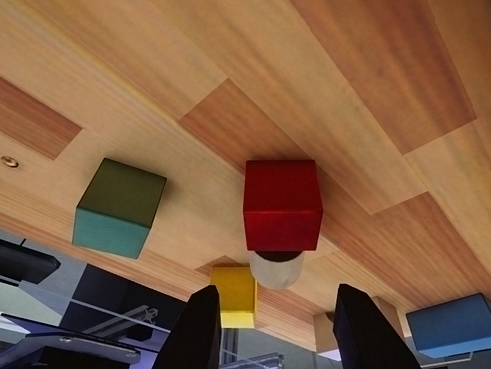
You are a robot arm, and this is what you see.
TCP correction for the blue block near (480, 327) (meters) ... 0.148 right / 0.084 down
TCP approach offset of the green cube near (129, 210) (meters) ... 0.011
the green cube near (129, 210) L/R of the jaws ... left
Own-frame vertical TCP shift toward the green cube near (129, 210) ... up
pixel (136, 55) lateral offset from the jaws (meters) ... 0.049 left
